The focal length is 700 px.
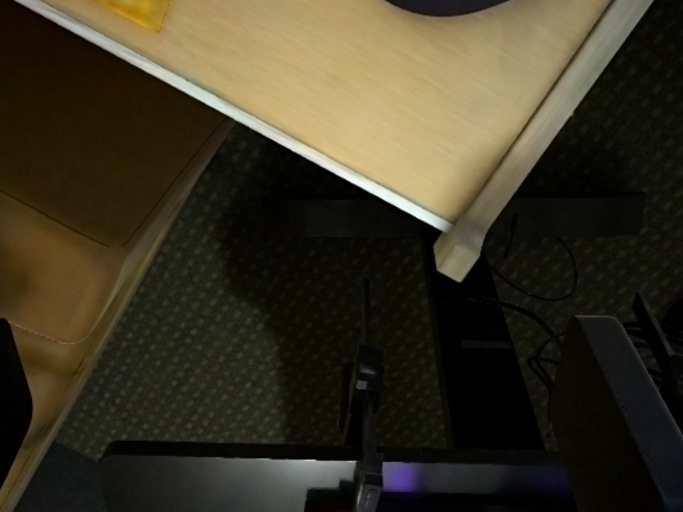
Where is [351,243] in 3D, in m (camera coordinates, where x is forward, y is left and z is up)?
(1.249, -0.017, 0.022)

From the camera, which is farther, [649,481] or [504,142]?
[504,142]

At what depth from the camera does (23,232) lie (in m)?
0.485

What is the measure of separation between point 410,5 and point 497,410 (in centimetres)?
40.4

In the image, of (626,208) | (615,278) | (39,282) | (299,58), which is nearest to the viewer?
(299,58)

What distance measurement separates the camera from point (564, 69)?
1.369ft

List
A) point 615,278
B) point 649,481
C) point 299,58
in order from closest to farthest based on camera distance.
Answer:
point 649,481 < point 299,58 < point 615,278

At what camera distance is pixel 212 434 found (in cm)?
146.0

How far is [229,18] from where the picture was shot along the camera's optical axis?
16.37 inches

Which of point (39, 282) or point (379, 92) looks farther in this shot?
point (39, 282)

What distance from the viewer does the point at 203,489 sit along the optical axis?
52.3 centimetres

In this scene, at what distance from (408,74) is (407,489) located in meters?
0.295

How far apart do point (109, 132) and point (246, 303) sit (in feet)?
2.381

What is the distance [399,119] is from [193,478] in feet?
0.988

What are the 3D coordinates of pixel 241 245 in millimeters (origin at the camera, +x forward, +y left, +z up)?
(1261, 181, 18)

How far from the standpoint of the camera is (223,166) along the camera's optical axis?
3.922ft

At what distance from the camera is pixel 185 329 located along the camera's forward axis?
1347 mm

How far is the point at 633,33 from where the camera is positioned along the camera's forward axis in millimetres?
1072

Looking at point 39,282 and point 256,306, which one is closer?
point 39,282

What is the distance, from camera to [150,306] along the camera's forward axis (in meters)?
1.328

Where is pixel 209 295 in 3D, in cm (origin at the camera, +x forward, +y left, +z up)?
(131.1, 24.9, -7.5)

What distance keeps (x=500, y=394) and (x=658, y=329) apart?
0.157m

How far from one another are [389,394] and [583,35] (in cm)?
106.4
